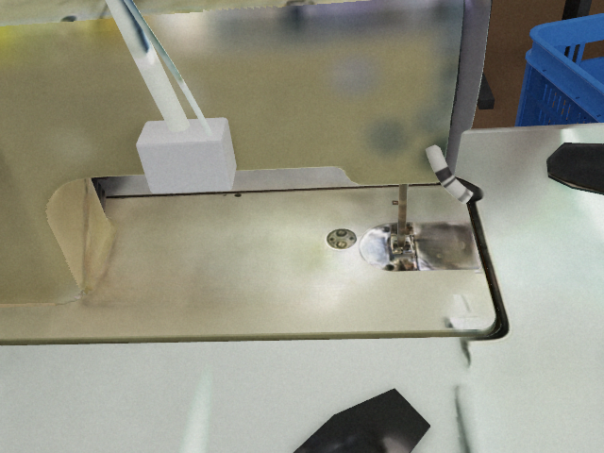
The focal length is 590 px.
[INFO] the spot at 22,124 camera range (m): 0.376
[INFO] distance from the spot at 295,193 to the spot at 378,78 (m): 0.232
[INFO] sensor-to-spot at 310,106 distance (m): 0.361
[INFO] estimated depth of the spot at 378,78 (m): 0.345
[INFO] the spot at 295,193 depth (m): 0.564
